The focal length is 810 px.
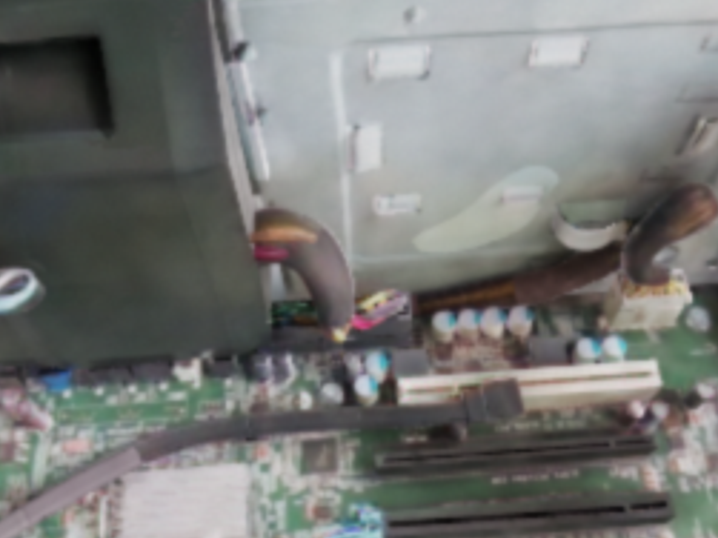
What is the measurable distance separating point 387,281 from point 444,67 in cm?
10.7

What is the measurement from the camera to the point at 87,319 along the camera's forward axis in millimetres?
238

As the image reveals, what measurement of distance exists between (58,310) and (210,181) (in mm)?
73

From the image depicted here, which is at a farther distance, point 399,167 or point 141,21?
point 399,167

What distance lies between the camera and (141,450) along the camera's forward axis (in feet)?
0.842

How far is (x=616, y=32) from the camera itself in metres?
0.190

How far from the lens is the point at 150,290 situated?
0.742 feet

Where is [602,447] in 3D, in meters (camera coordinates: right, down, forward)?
(0.077, 0.056, 0.256)

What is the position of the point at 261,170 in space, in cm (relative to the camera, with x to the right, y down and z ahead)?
(-2.6, -2.7, 21.9)

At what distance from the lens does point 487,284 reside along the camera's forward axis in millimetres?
287

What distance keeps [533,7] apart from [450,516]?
0.150m

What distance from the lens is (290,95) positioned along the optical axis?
0.655ft

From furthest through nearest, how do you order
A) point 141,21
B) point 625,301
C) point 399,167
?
1. point 625,301
2. point 399,167
3. point 141,21

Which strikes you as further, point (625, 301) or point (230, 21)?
point (625, 301)

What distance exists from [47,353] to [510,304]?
155 mm

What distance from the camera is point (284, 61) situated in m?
0.189

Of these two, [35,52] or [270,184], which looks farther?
[270,184]

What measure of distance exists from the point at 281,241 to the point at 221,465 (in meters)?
0.077

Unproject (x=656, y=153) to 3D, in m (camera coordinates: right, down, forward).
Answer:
(0.087, -0.034, 0.233)

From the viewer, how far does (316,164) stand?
224 mm

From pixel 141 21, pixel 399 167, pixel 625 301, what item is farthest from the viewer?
pixel 625 301

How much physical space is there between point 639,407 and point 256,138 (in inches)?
5.91

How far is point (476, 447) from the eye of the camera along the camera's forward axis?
0.258 metres
